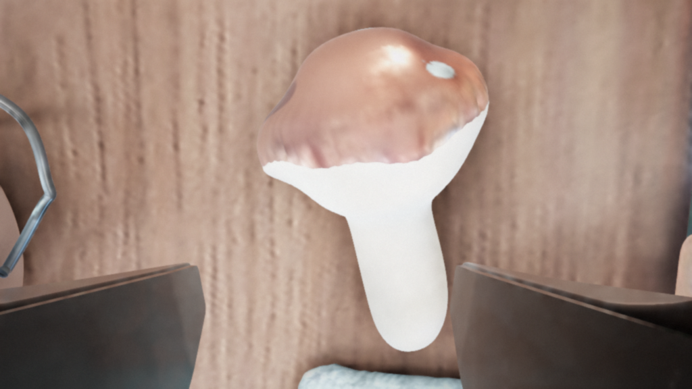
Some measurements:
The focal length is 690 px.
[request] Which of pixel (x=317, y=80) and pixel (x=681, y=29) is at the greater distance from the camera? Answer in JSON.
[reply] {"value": "pixel (x=681, y=29)"}
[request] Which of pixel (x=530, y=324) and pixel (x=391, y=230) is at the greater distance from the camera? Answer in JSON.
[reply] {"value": "pixel (x=391, y=230)"}
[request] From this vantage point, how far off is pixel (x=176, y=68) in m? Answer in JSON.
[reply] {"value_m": 0.180}
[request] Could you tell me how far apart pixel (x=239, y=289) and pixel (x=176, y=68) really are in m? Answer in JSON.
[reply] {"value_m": 0.063}
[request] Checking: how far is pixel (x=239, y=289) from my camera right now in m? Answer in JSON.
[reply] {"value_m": 0.195}
